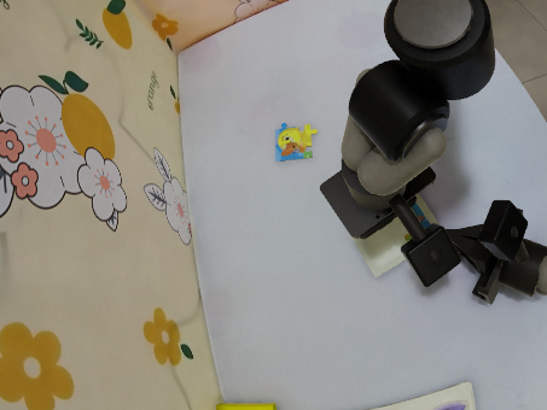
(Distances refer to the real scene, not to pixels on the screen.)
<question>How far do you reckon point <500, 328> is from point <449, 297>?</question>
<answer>86 mm</answer>
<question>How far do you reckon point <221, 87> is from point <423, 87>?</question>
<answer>470 mm</answer>
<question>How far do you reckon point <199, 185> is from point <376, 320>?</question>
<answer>348 mm</answer>
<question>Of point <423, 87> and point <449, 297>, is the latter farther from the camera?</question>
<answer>yes</answer>
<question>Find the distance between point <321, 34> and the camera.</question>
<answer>522 mm</answer>
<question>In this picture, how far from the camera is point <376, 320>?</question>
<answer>364 mm</answer>
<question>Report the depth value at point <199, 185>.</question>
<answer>517 mm</answer>
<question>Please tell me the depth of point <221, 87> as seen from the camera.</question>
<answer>567 mm</answer>
